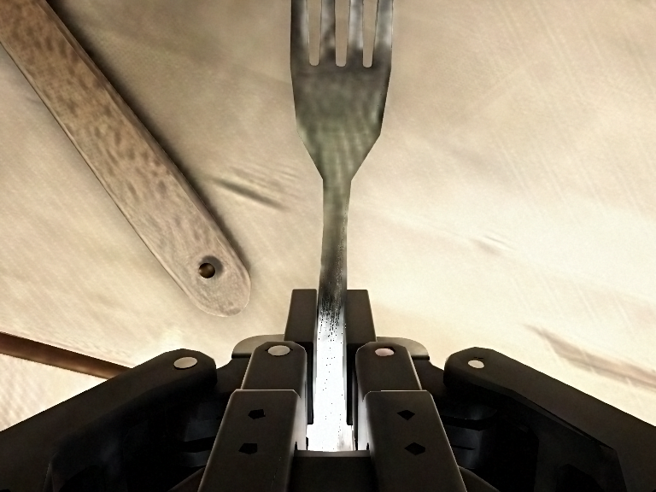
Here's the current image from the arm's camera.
Between the point at (401, 459) and the wooden spoon at (67, 78), the object deeper in the scene is the wooden spoon at (67, 78).
Between the point at (492, 116) and the point at (362, 4), the object deeper in the scene is the point at (492, 116).
Relative to the camera, the point at (79, 232) sits at a depth of 23 centimeters.
The point at (434, 267) is at a depth of 23 centimeters.
Measured in 3D, the distance from the point at (492, 116) to the wooden spoon at (67, 78) is 15 centimeters.
From the lens, the point at (625, 214) is about 23 centimeters away.
From the lens, the point at (459, 130) is about 22 centimeters away.
